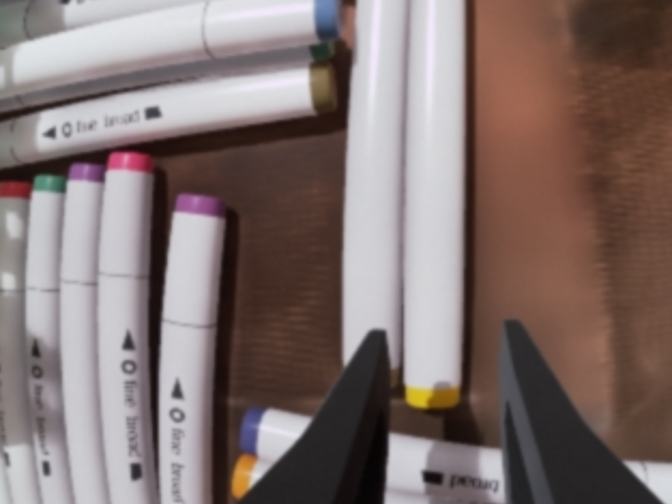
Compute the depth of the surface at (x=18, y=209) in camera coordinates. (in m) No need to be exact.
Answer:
It's about 0.17 m away.
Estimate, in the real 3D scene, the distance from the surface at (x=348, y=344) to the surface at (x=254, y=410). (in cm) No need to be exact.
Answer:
The distance is about 4 cm.
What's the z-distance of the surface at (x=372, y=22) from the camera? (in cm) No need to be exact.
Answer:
14 cm or so.
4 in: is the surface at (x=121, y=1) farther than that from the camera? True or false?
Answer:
True
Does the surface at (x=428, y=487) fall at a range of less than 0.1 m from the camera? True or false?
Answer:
False
